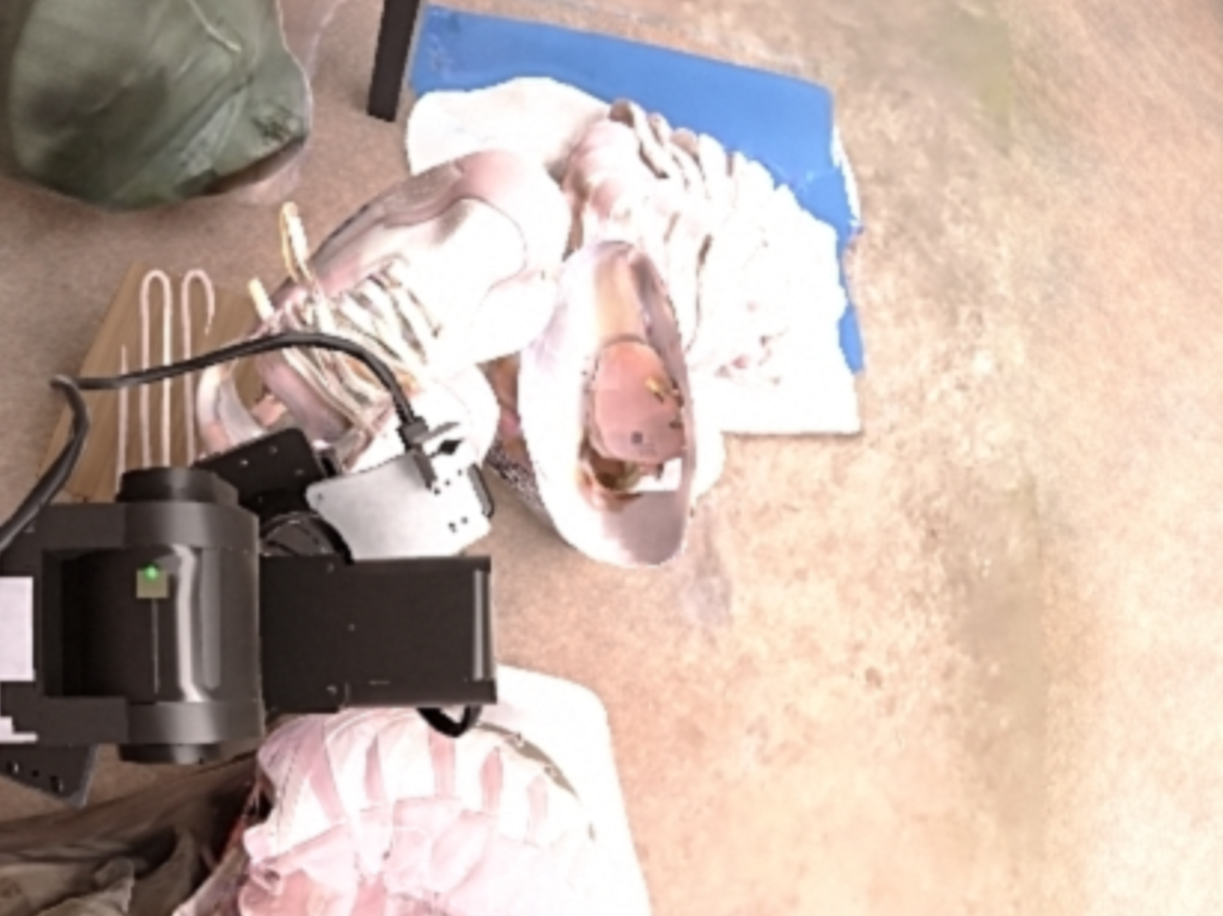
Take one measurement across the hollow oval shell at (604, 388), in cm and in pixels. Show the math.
Real size ≈ 26.1 cm
Endpoints: (576, 250), (640, 567)
Size in pixels = √((640 - 576)² + (567 - 250)²) = 323 px
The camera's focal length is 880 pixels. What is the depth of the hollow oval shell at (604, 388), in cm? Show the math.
Distance from the camera = focal length · real size / size in pixels = 880 · 26.1 / 323 = 71.1 cm
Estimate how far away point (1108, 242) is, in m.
1.561
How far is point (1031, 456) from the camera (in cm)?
137.5
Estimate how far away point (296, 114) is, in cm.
96.0
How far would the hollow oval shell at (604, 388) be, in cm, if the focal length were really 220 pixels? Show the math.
Distance from the camera = focal length · real size / size in pixels = 220 · 26.1 / 323 = 17.8 cm
